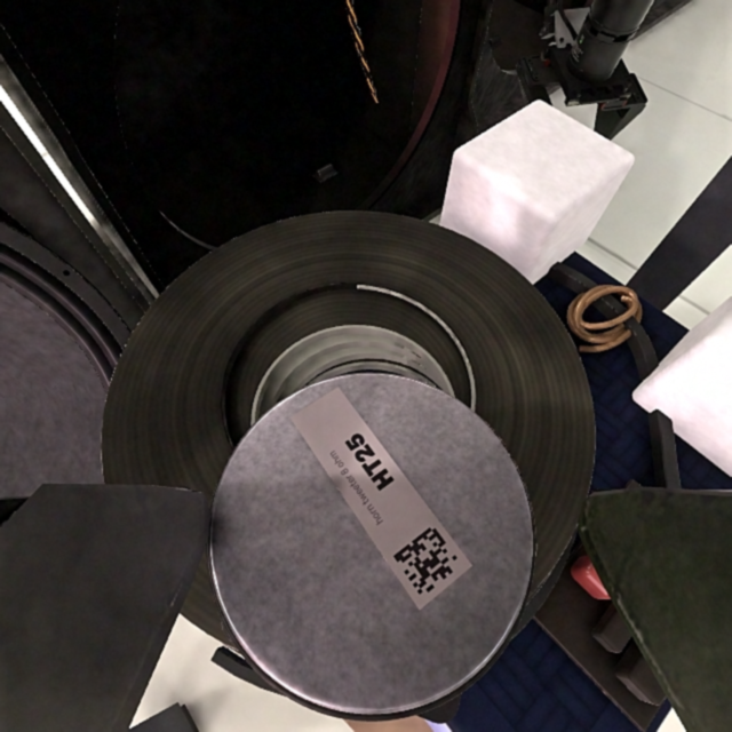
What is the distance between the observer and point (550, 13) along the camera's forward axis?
577mm

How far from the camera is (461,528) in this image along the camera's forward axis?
105mm

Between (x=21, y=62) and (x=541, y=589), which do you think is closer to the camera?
(x=541, y=589)

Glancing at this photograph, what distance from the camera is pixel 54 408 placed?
17.39 inches

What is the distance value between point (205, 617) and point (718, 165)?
1.11 meters

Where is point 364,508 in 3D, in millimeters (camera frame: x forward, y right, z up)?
(107, 0, -34)

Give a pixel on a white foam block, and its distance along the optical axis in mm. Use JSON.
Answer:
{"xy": [534, 195], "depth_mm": 225}

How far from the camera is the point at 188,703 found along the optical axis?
1.534 ft

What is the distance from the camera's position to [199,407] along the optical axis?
0.692 ft

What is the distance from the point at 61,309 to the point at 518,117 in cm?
39.6

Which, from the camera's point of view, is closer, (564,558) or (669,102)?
(564,558)

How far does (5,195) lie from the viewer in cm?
34.5

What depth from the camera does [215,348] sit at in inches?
8.89

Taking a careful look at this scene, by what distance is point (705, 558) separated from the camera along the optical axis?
66 millimetres

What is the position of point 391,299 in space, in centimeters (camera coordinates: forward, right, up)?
(24.8, 1.4, 3.7)

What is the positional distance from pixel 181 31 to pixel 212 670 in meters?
0.86

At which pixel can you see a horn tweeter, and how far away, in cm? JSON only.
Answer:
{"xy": [392, 564], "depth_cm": 10.1}

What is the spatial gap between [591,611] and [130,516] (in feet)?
0.66

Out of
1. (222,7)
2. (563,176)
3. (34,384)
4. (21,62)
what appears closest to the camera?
(563,176)
